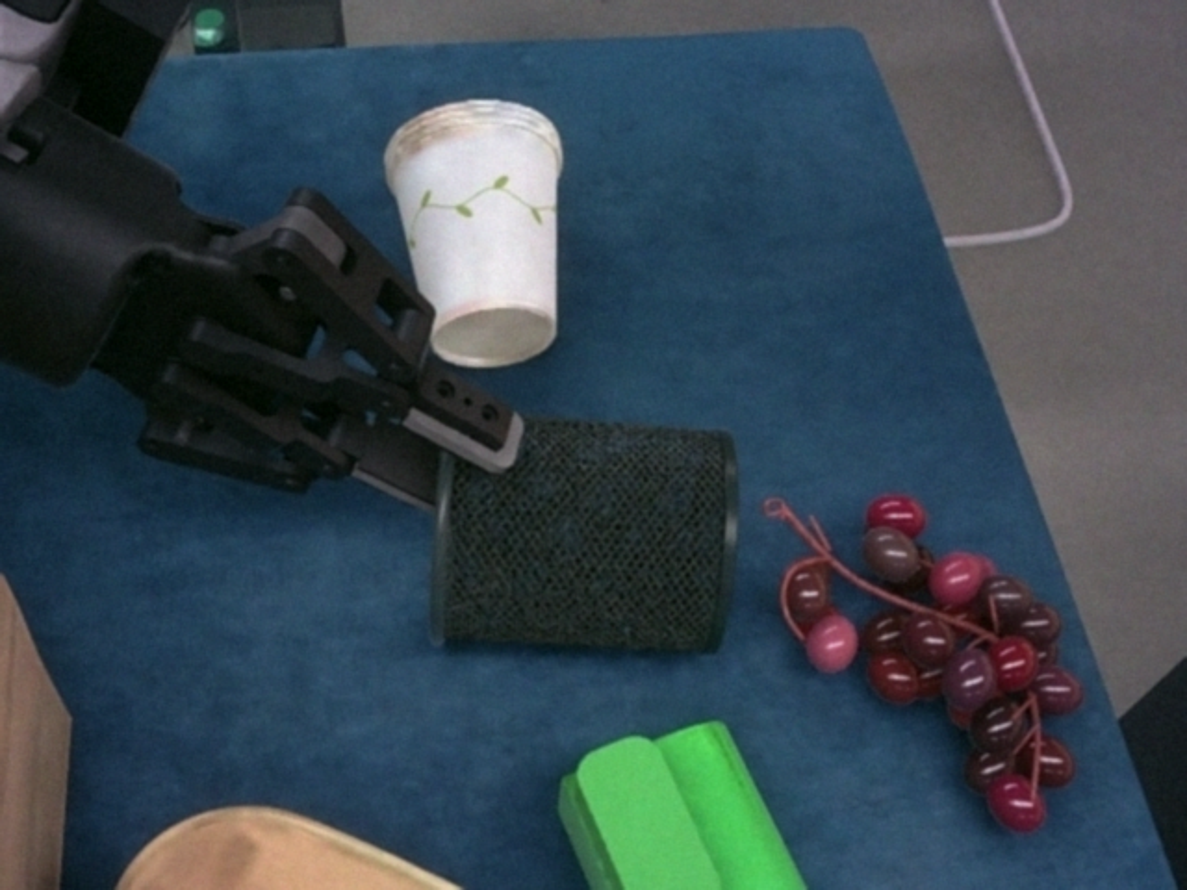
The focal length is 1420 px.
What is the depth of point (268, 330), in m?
0.415
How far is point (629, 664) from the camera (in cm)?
52.9
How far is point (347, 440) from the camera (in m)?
0.466
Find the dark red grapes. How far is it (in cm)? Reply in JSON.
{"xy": [1011, 649], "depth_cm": 49.6}
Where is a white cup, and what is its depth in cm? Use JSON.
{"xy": [459, 221], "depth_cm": 56.0}
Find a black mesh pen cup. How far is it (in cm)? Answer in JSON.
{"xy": [724, 507], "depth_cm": 47.4}
